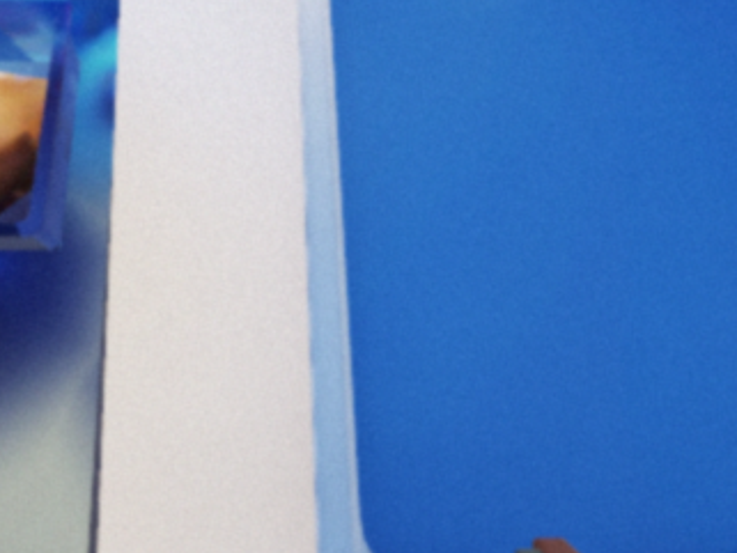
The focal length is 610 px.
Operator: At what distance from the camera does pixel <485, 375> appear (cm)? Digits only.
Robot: 23.0
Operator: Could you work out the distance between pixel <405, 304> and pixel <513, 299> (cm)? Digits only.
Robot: 3.9
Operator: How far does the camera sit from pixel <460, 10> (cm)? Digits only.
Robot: 26.2
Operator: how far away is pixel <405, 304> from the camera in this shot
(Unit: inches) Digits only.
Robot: 9.1
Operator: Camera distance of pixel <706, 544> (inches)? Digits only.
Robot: 9.2
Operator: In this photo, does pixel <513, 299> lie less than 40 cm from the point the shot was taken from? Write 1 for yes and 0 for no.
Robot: 1
